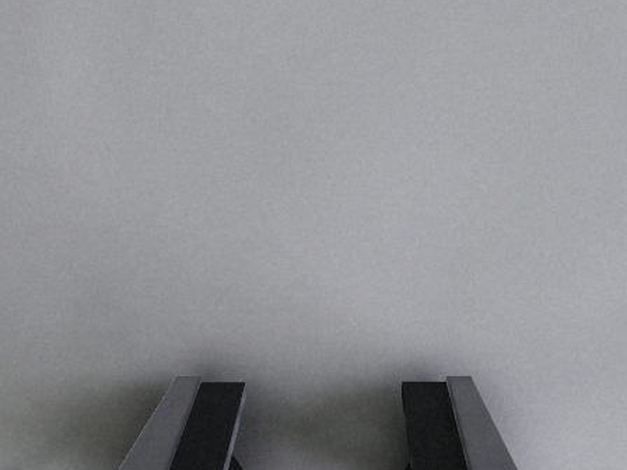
Input: Looking at this photo, what's the depth of the spot at pixel (574, 105)? Reply in plain English.
Output: The depth is 18.7 centimeters.
Input: Checking: how far is the spot at pixel (136, 216) from my camera right now? Reply in plain English.
Output: Somewhere near 18.9 centimeters.
Input: Guess how far the spot at pixel (556, 169) is from the lens. Reply in plain English.
Output: Somewhere near 18.7 centimeters.
